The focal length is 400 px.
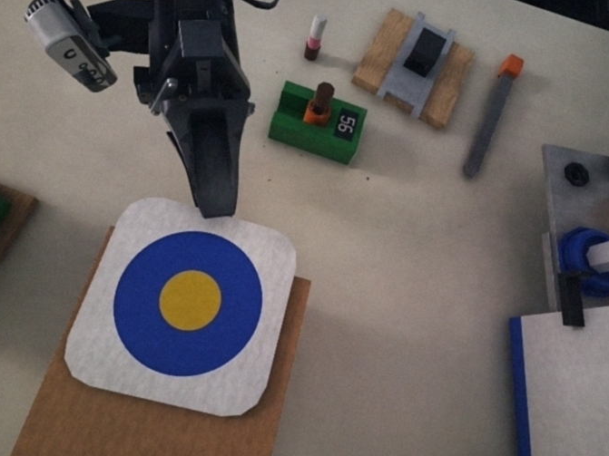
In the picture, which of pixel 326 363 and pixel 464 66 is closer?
pixel 326 363

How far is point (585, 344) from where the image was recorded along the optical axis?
31.4 cm

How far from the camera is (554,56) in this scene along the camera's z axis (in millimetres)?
539

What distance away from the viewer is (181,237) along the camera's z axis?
27.0 cm

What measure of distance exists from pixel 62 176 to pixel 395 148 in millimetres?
339

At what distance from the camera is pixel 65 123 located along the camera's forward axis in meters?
0.388

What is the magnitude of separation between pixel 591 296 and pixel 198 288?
13.87 inches

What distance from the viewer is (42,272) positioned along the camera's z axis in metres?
0.347

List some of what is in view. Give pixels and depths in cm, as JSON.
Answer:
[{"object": "vial", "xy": [314, 34], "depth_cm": 42.6}, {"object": "white octagonal peg", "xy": [602, 247], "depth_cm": 35.3}, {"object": "grey bar", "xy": [482, 137], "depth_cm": 46.3}, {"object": "green block", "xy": [341, 142], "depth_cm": 40.1}]

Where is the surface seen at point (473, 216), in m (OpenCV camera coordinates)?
(0.188, -0.013, 0.442)

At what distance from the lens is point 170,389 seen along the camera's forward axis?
24.3 cm

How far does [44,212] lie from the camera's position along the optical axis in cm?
36.2

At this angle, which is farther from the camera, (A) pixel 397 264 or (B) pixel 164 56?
(A) pixel 397 264

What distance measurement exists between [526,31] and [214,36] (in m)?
0.526

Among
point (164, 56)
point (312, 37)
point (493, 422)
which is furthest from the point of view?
point (312, 37)

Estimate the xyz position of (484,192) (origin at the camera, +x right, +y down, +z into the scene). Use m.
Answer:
(0.205, -0.041, 0.453)

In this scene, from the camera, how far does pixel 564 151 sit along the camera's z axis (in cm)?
41.4

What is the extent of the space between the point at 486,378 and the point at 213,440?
0.275 metres
